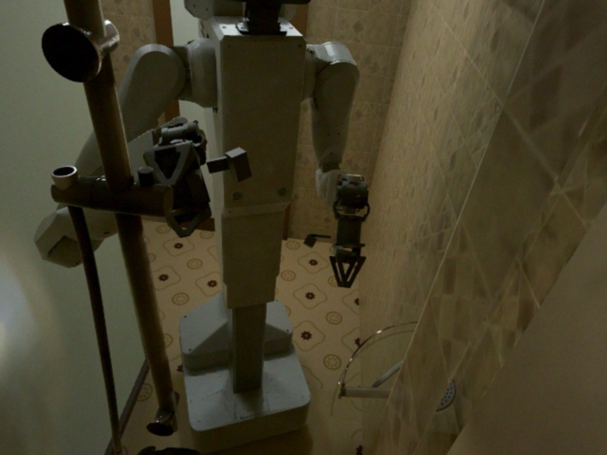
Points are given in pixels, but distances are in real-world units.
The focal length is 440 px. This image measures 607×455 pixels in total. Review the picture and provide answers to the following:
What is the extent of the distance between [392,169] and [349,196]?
1102 mm

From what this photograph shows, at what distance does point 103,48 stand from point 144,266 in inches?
9.48

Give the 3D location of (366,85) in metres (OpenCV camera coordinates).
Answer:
(0.336, -0.754, 2.344)

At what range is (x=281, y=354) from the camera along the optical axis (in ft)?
6.53

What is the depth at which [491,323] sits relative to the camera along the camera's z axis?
2.681 ft

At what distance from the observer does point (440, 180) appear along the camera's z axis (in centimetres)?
125.8

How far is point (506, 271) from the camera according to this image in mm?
428

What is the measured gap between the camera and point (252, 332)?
1.61 metres

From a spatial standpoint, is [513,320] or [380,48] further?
[380,48]

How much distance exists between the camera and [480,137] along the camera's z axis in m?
0.99

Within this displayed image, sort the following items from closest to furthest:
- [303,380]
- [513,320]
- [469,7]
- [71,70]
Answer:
[71,70] < [513,320] < [469,7] < [303,380]

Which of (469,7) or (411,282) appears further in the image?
(411,282)

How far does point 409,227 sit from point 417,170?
8.00 inches

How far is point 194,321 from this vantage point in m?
1.91

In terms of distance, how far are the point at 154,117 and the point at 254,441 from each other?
4.971ft

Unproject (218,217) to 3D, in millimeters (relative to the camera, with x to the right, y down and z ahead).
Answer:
(-248, -29, 1285)

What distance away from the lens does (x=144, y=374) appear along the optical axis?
82.23 inches
